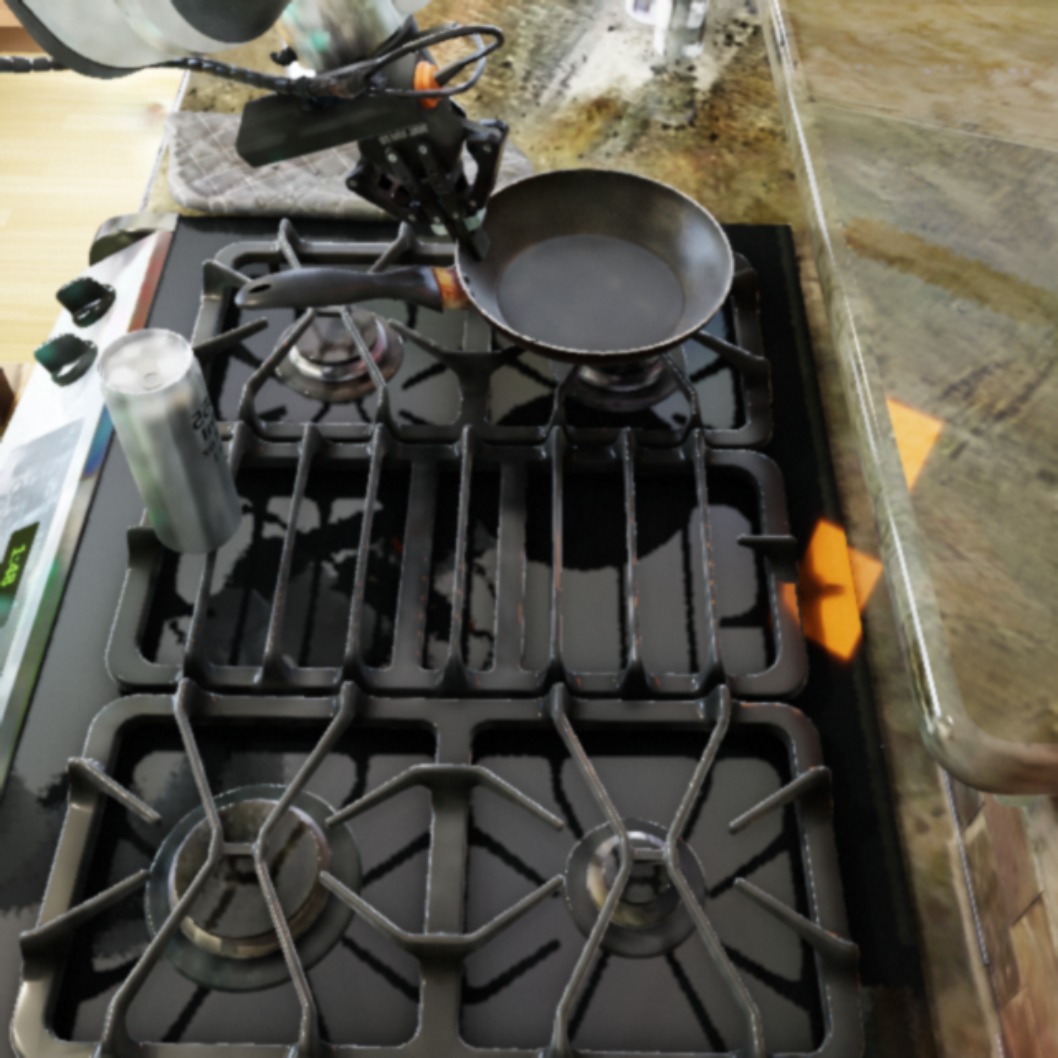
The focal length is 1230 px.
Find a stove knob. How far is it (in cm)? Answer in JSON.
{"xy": [78, 357], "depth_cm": 100.9}
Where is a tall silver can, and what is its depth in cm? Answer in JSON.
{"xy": [166, 457], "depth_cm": 72.5}
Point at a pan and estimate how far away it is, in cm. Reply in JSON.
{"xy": [566, 275], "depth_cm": 92.9}
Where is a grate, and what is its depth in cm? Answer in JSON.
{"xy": [471, 377], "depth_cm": 93.7}
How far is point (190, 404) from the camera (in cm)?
70.9
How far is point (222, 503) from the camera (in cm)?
78.2
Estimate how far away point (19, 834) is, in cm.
74.5
